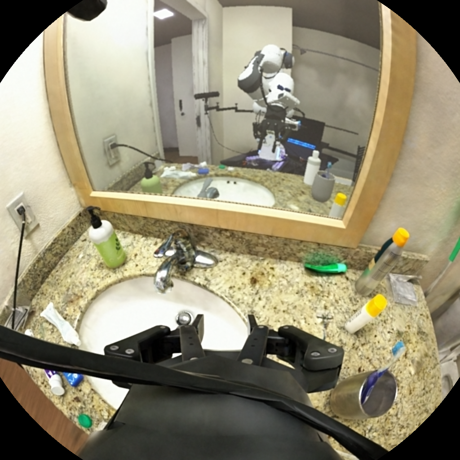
How far sideways must you move the gripper to be aligned with the metal tap at pixel (181,261), in centimetres? A rough figure will do. Just the number. Count left as positive. 11
How far sideways must you move the gripper to be aligned with the white bottle at pixel (359,321), in centimetres? A rough figure will do. Just the number. Positive means left. -26
How far sideways must you move the gripper to be aligned with the grey spray can at pixel (368,277), in centimetres? A rough figure will do. Just the number. Count left as positive. -32
How far sideways must you move the gripper to be aligned with the faucet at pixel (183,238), in centimetres? A rough figure will do. Just the number. Use signs: + is left. 10
